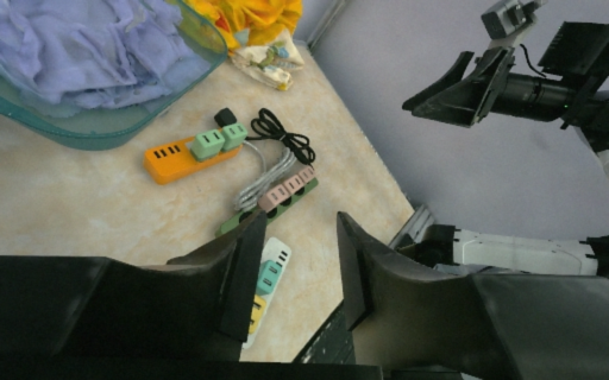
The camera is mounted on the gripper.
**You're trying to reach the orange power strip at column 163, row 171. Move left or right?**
Left.

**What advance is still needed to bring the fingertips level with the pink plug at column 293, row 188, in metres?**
Around 0.185 metres to go.

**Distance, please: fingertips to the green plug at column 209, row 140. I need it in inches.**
That's about 10.8 inches.

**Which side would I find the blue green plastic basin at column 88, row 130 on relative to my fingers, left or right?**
The answer is left.

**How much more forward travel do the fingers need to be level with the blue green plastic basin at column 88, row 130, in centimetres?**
Around 19.6 centimetres forward.

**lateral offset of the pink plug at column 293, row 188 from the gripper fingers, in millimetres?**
Estimate: 21 millimetres left.

